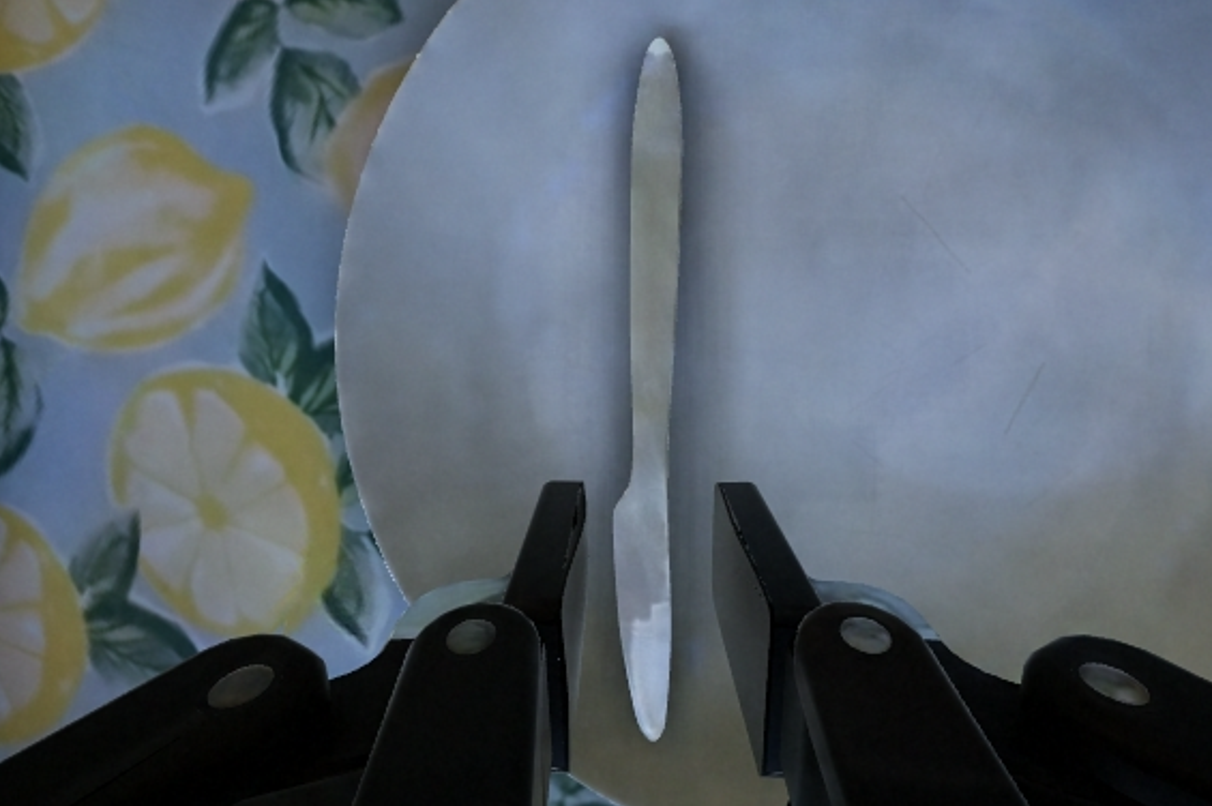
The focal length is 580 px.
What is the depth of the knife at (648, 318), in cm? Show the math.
Physical span: about 15.2 cm
Edge pixels: (639, 724), (655, 39)
Span in pixels = sqrt((655 - 639)^2 + (724 - 39)^2) = 685 px
Depth = focal length * physical span / span in pixels = 580 * 15.2 / 685 = 12.9 cm
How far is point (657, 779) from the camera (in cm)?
12.9
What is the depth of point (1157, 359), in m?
0.12
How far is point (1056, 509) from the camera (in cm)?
12.9
